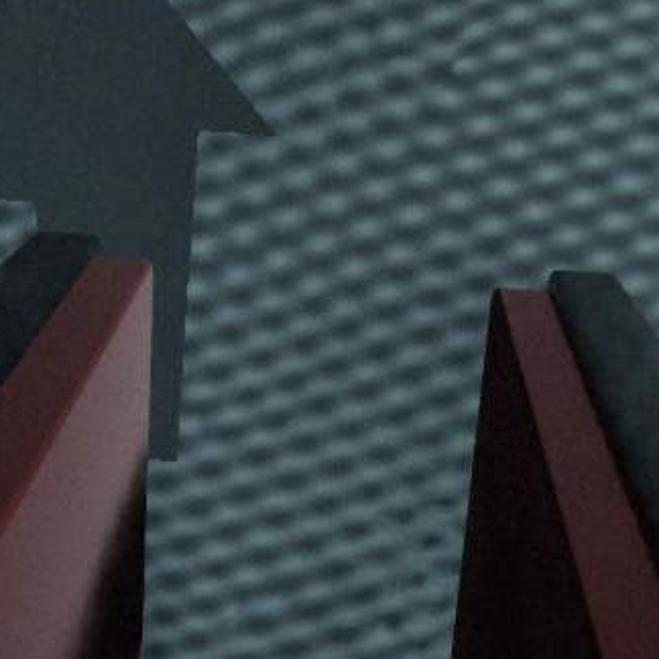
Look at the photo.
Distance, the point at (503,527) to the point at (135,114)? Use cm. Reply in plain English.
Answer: roughly 10.6 centimeters
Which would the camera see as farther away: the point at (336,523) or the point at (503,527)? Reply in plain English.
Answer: The point at (336,523), I'd say.
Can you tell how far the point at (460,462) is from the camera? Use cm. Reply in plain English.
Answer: 15.6 centimeters from the camera.
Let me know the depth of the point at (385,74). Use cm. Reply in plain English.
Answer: About 15.3 centimeters from the camera.
